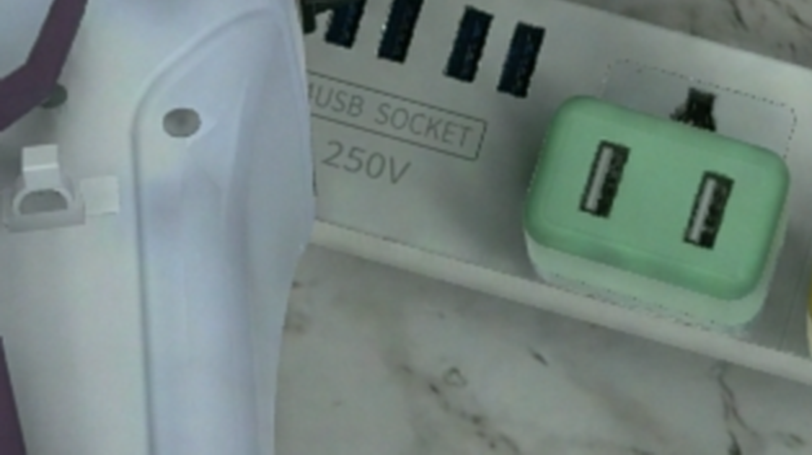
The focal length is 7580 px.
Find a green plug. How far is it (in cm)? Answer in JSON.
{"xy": [699, 202], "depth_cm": 126.2}
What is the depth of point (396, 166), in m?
1.307
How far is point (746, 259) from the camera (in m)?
1.258
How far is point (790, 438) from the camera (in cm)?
133.1
